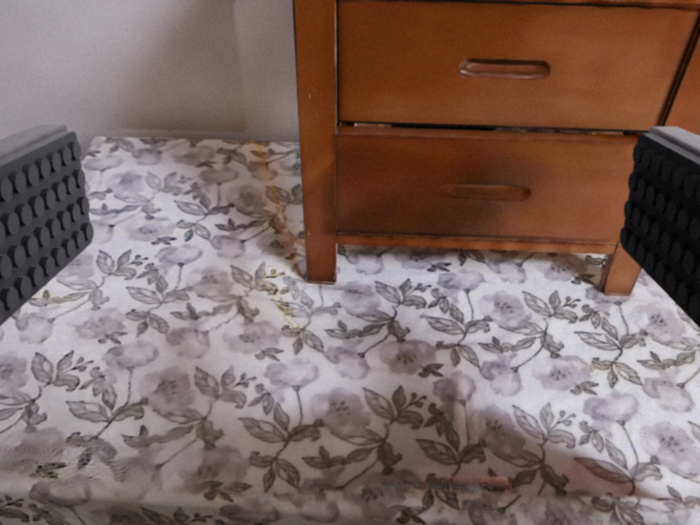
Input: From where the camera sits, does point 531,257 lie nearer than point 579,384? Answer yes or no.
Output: no
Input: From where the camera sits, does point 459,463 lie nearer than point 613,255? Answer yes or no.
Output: yes
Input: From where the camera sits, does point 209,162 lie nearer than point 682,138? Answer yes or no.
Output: no
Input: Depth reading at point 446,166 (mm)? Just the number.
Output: 855
